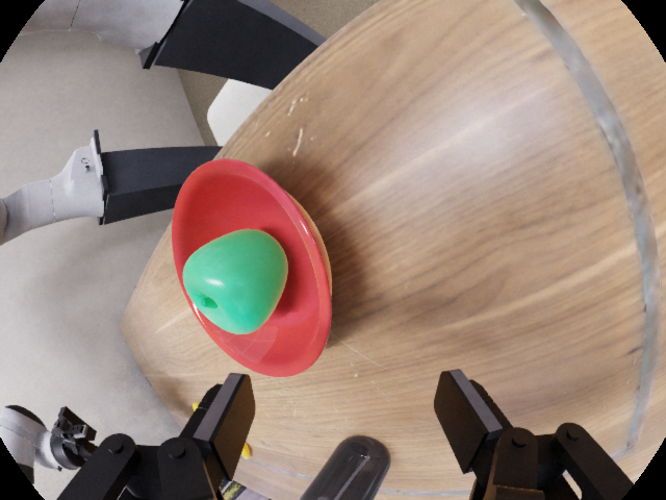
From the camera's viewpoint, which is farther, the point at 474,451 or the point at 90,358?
the point at 90,358

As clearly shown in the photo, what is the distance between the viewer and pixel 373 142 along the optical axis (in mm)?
154

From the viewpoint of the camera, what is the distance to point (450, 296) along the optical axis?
0.16 metres

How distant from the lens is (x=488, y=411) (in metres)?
0.06

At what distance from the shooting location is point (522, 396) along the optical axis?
14.2cm

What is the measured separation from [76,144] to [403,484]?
1676 millimetres

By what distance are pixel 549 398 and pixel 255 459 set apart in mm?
571

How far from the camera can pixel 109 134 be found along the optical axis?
945 mm

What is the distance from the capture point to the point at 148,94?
1.20 metres

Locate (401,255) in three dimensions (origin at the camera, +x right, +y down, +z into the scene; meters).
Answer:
(0.044, 0.004, 0.165)

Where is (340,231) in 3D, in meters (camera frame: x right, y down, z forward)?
(0.005, -0.013, 0.182)

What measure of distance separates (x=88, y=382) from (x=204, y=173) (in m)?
1.05

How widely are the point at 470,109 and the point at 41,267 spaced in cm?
128.6

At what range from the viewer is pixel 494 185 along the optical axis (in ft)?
0.41

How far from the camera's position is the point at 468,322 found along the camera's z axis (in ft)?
0.50

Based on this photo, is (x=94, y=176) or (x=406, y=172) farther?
(x=94, y=176)

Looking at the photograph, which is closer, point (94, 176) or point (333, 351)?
point (333, 351)
